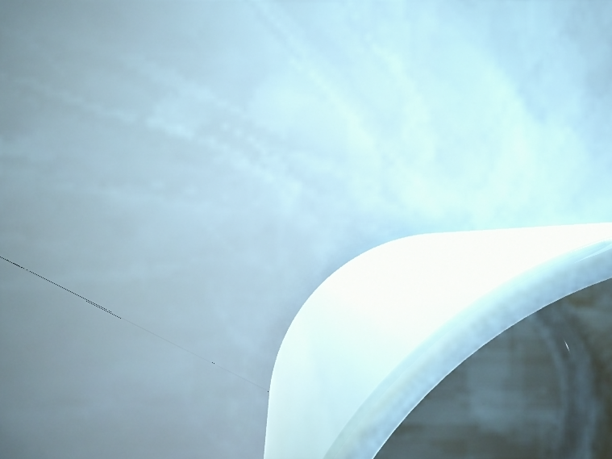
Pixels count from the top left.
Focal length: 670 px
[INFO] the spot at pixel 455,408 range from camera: 15.5 cm
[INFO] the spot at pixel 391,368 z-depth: 6.1 cm
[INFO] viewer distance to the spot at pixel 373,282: 10.5 cm
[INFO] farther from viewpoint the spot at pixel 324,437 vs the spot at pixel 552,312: the spot at pixel 552,312
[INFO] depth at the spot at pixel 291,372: 10.9 cm
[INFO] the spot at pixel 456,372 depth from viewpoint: 15.4 cm
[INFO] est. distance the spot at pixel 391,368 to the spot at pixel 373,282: 4.4 cm
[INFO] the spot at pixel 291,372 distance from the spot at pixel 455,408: 6.2 cm
